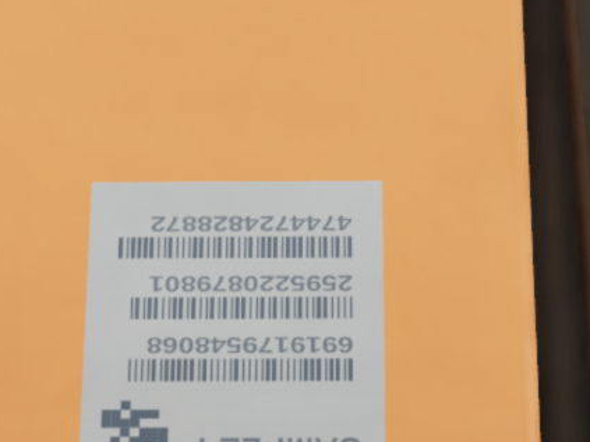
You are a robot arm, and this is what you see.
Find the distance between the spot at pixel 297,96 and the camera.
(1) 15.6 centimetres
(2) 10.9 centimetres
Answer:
(1)
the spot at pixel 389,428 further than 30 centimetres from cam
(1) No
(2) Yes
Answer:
(1)
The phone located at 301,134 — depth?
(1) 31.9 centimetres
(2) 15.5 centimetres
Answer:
(2)
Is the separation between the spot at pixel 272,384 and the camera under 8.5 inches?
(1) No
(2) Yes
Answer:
(2)
